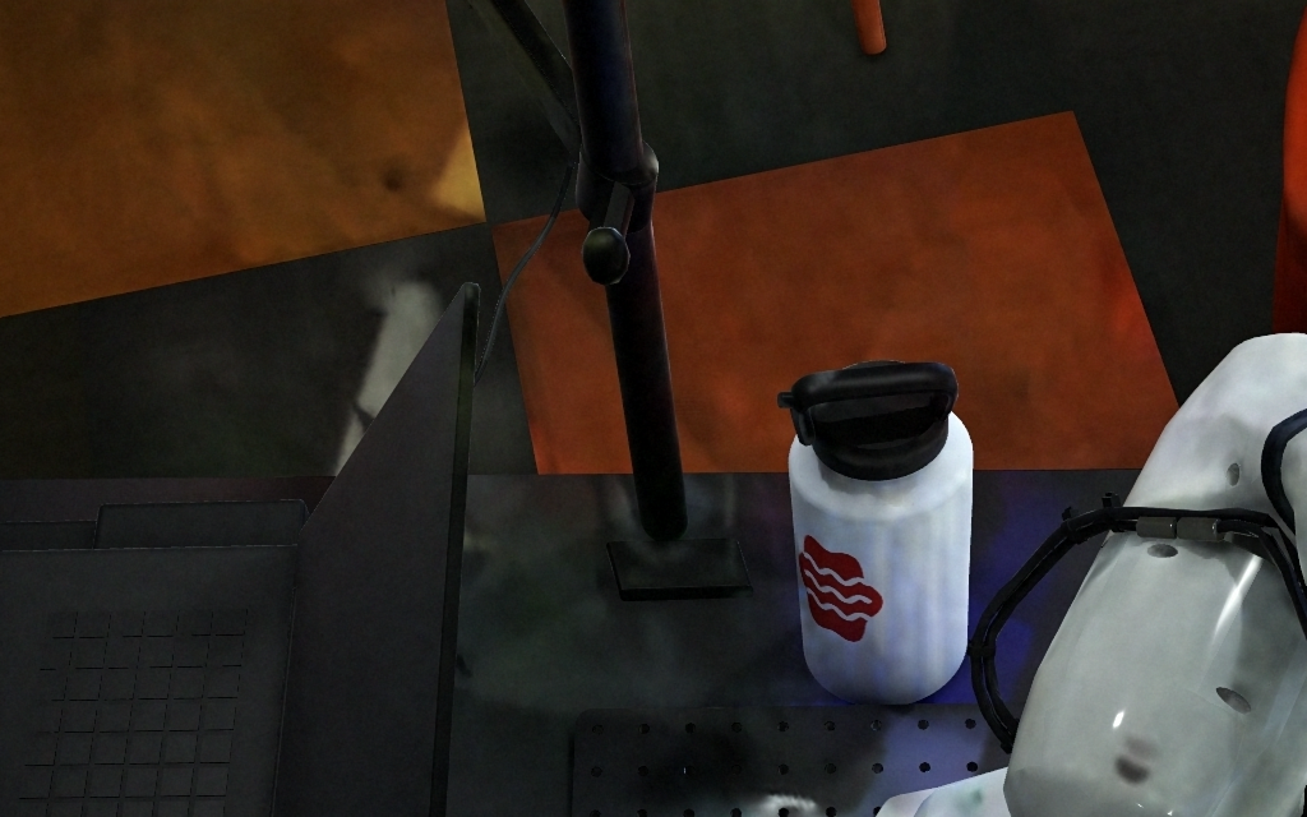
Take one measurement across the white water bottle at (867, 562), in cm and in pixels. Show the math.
Real size: about 9.0 cm
Opposite edges: (796, 568), (969, 554)
Size in the image = sqrt((969 - 796)^2 + (568 - 554)^2) = 174 px
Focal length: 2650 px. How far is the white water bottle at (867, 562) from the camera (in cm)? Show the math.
Depth = focal length * real size / size in the image = 2650 * 9.0 / 174 = 137.1 cm
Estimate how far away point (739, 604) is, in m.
1.507
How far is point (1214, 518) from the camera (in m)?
1.007
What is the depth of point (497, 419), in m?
2.589
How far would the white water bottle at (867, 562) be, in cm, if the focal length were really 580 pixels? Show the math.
Depth = focal length * real size / size in the image = 580 * 9.0 / 174 = 30.0 cm
